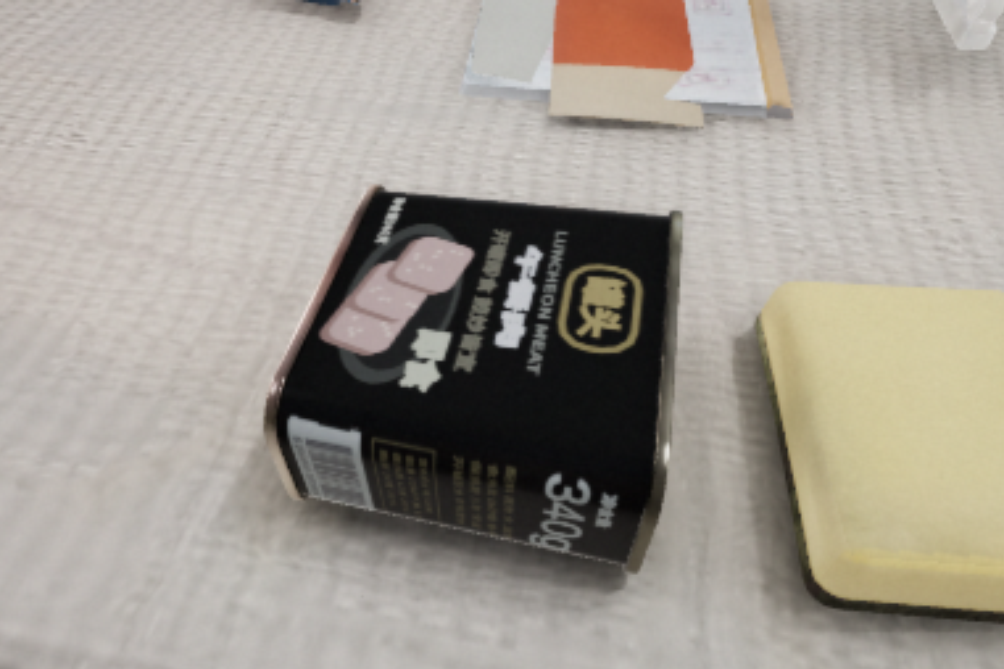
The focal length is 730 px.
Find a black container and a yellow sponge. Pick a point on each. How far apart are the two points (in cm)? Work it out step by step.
Black container: pixel (409, 354), depth ≈ 17.0 cm
Yellow sponge: pixel (892, 388), depth ≈ 18.4 cm
Difference in the image plane ≈ 12.0 cm
Depth difference = 18.4 − 17.0 = 1.4 cm
Straight-line distance = √(difference in the image plane² + depth difference²) = √(12.0² + 1.4²) = 12.1 cm
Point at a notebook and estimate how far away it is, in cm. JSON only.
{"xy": [739, 53], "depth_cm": 33.5}
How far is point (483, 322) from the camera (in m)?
0.175
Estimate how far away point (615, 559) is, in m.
0.172
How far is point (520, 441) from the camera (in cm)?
15.5
